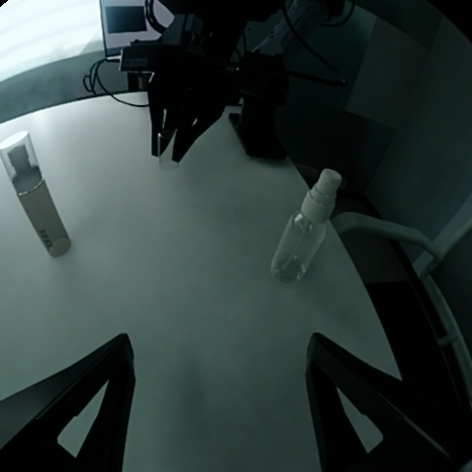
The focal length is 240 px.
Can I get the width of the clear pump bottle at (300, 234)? 31 mm
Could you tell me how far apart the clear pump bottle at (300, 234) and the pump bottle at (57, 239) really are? approx 218 mm
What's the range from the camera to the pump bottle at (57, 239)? 188 mm or so.
